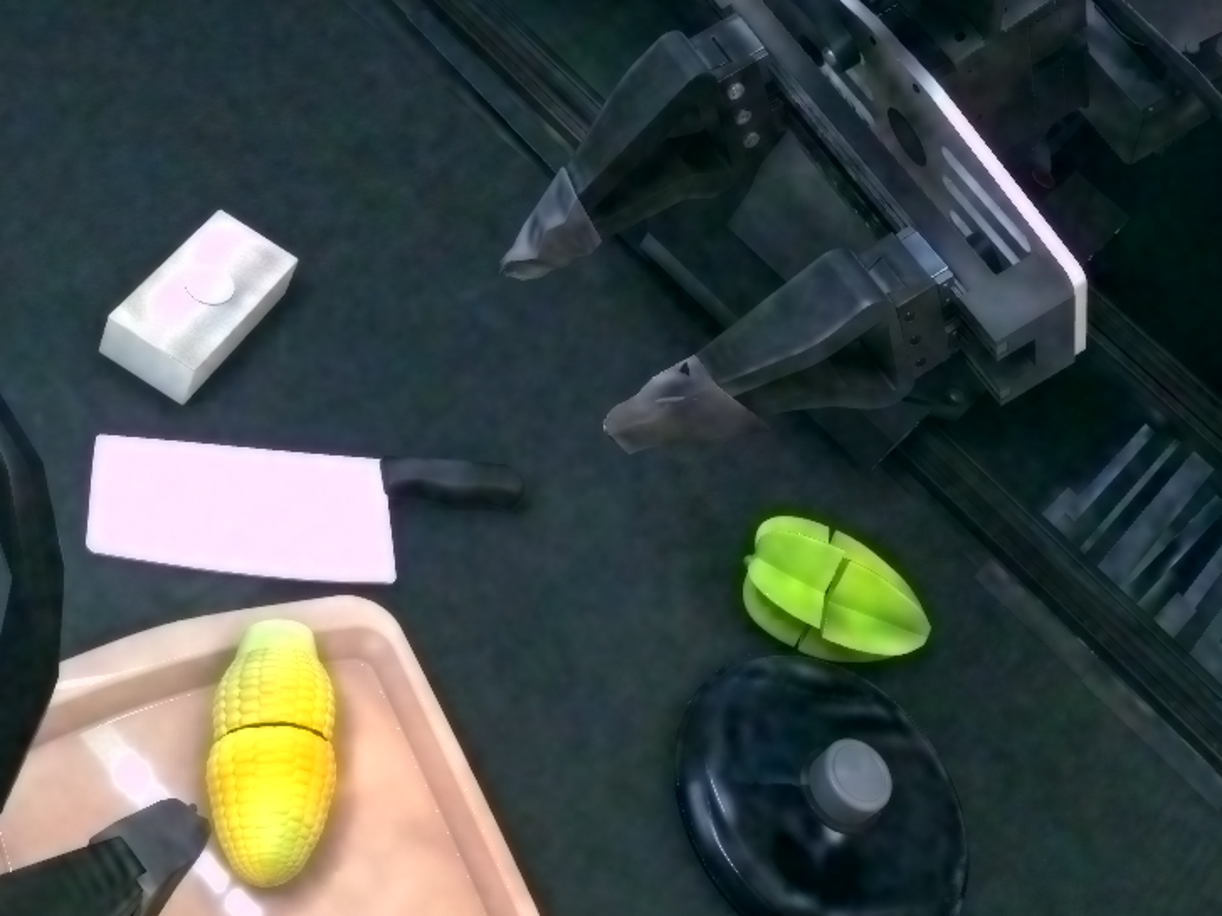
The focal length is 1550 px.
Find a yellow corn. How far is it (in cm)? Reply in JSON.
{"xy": [269, 671], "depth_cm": 46.2}
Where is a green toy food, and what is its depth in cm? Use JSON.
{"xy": [792, 585], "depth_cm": 57.1}
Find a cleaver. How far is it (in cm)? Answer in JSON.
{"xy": [335, 496], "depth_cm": 55.0}
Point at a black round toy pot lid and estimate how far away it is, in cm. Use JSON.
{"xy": [834, 844], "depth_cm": 52.5}
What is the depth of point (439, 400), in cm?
60.5
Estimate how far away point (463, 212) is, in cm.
68.0
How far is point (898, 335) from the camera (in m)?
0.391
